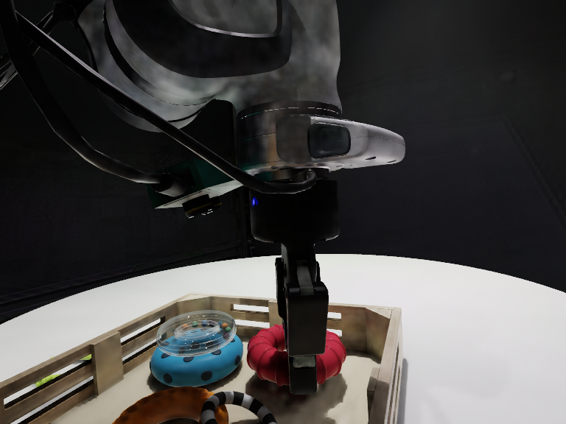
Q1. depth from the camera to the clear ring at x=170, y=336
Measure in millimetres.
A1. About 333 millimetres

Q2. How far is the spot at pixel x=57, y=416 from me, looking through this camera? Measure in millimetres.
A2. About 292 millimetres

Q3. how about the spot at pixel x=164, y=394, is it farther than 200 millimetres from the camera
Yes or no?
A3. Yes

